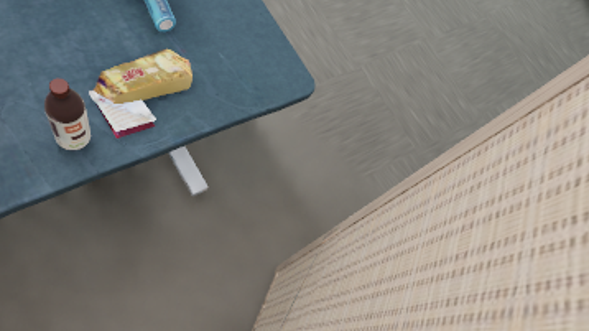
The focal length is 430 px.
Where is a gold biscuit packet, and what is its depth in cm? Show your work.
Pixel: (130, 88)
Opposite edges: (93, 90), (190, 65)
Apparent size = sqrt((190 - 93)**2 + (90 - 65)**2) = 100 px
Real size ~ 22.1 cm
Depth = focal length * real size / apparent size = 430 * 22.1 / 100 = 95.0 cm
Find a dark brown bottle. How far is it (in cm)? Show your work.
Pixel: (61, 112)
Opposite edges: (49, 123), (86, 115)
Apparent size = sqrt((86 - 49)**2 + (123 - 115)**2) = 38 px
Real size ~ 6.6 cm
Depth = focal length * real size / apparent size = 430 * 6.6 / 38 = 74.7 cm
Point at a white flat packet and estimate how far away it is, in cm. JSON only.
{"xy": [132, 112], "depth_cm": 92.6}
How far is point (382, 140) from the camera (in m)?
2.042
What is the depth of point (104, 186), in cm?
163.8
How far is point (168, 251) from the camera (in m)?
1.625
